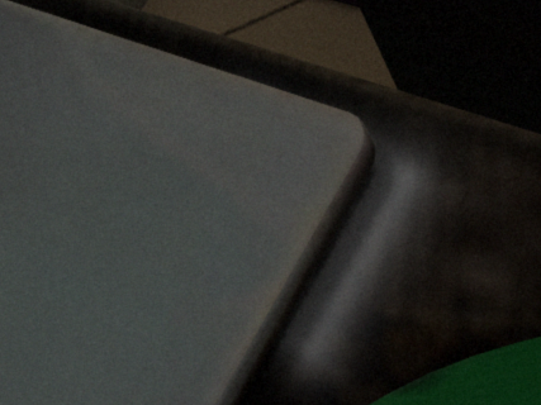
Distance of the point at <227, 306> relative to the point at <508, 349>? In inches, please. 2
So how far away from us is the point at <227, 306> in this picture? In inches, please. 6
Along the viewing direction, how far away is the point at <81, 341>? In inches, please. 6
So is the point at <34, 398> further from the camera than 14 inches, would you say? (yes/no) No
Would you say the point at <107, 123> lies more than 13 inches from where the camera is? (yes/no) No
Next, the distance between the point at <34, 398> and the point at <107, 123>. In inches, please. 2
From the camera's point of view, is the point at <94, 346> more than 9 inches away? (yes/no) No
Along the viewing direction, how far away is the point at <508, 349>? In inches, please. 4
